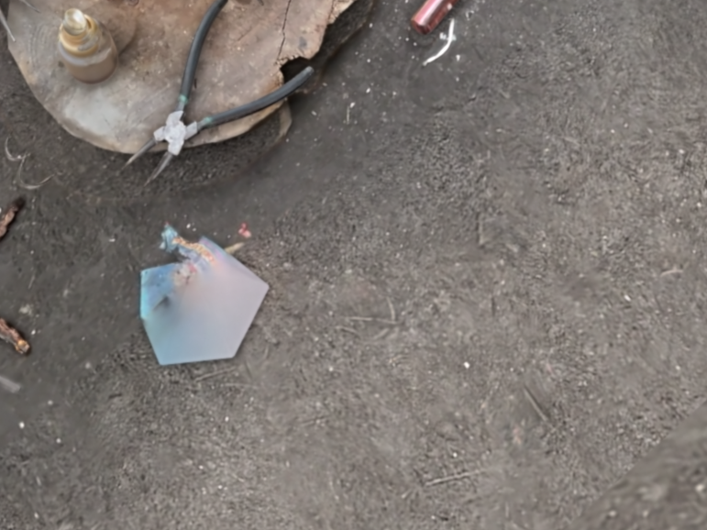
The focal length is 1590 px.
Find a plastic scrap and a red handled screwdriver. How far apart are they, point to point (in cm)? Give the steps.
Plastic scrap: at (187, 306), depth ≈ 124.4 cm
Red handled screwdriver: at (427, 20), depth ≈ 129.3 cm
Offset in the image plane ≈ 29.6 cm
Depth offset = 129.3 − 124.4 = 4.9 cm
Distance = √(offset in the image plane² + depth offset²) = √(29.6² + 4.9²) = 30.0 cm
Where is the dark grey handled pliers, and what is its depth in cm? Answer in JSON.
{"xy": [177, 139], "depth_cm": 122.0}
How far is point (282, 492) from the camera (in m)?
1.227
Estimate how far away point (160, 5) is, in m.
1.256
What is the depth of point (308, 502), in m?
1.228
